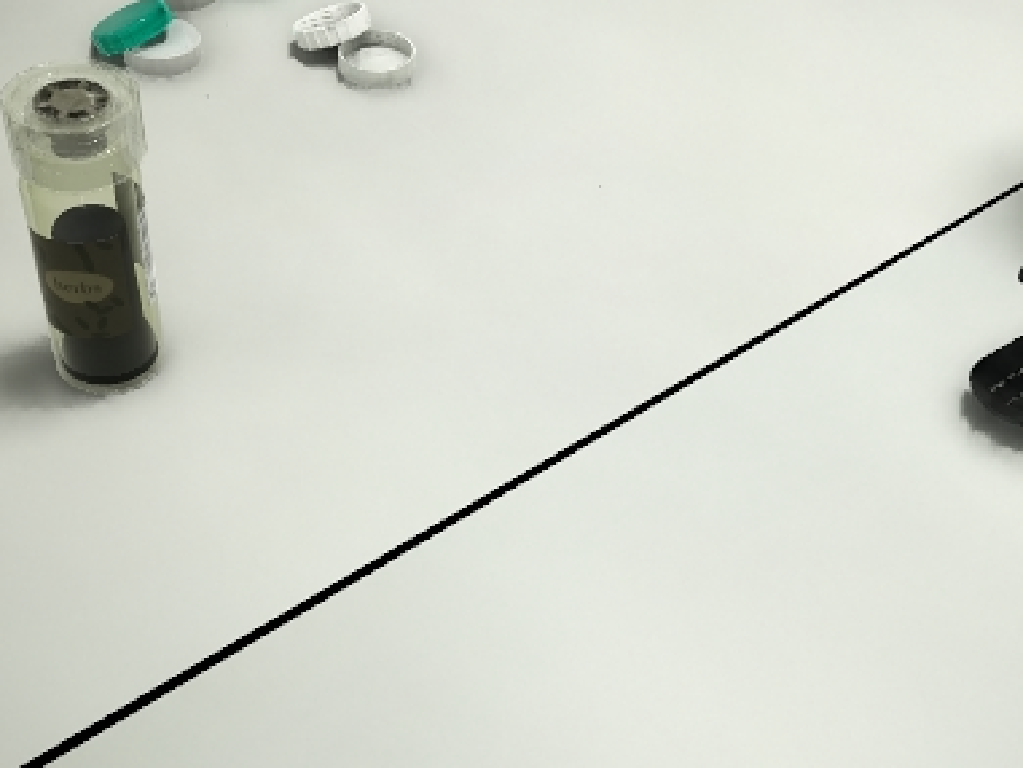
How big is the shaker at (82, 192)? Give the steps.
Actual size ≈ 13.6 cm
Opposite edges: (64, 59), (111, 391)
Size in the image = √((111 - 64)² + (391 - 59)²) = 335 px
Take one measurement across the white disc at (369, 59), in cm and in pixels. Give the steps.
Actual size ≈ 4.0 cm
Opposite edges: (338, 59), (416, 59)
Size in the image = 416 - 338 = 78 px
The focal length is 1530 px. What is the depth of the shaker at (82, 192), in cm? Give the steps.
Depth = focal length × actual size / size in the image = 1530 × 13.6 / 335 = 62.1 cm
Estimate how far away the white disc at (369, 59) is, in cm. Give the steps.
Depth = focal length × actual size / size in the image = 1530 × 4.0 / 78 = 78.5 cm
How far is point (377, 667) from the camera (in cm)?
53.7
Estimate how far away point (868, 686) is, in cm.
55.6
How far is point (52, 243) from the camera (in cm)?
56.5
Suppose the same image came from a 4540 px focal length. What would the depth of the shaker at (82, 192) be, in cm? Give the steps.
Depth = focal length × actual size / size in the image = 4540 × 13.6 / 335 = 184.3 cm
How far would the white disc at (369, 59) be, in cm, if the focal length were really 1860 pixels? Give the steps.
Depth = focal length × actual size / size in the image = 1860 × 4.0 / 78 = 95.4 cm
